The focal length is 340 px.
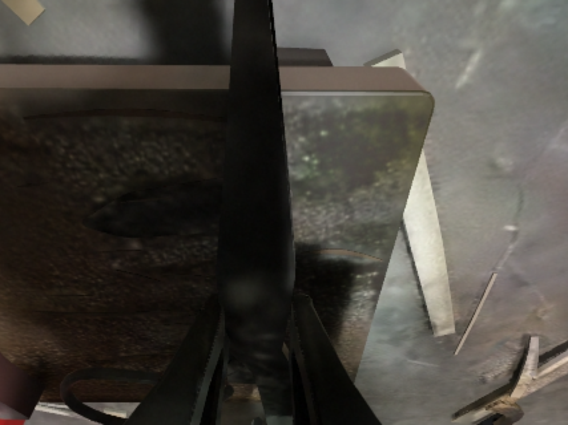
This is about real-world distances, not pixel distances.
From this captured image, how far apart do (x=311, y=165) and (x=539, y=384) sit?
1.438ft

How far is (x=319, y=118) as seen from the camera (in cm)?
8.4

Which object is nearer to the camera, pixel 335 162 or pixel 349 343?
pixel 335 162

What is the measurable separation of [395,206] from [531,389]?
419 millimetres

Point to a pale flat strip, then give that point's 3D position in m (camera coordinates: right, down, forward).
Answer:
[418,202], at (0.084, -0.006, 0.215)

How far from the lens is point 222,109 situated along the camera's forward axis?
0.082 metres

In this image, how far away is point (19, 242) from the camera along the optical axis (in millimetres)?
107

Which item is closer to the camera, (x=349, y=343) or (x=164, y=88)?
(x=164, y=88)

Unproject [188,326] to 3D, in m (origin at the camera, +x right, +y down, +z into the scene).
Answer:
(-0.040, 0.047, 0.138)

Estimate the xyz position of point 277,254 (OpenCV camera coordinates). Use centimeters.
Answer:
(-0.2, 1.0, 8.0)

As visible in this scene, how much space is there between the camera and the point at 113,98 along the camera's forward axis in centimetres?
7.9

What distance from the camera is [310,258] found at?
11.5 cm

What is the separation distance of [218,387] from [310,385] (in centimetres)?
3.3

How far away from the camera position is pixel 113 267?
0.115 metres

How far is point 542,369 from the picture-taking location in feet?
1.134

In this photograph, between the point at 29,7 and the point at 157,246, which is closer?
the point at 157,246

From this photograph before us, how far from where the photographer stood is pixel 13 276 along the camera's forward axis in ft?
0.384

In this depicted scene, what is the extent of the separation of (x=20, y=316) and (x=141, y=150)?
100 mm
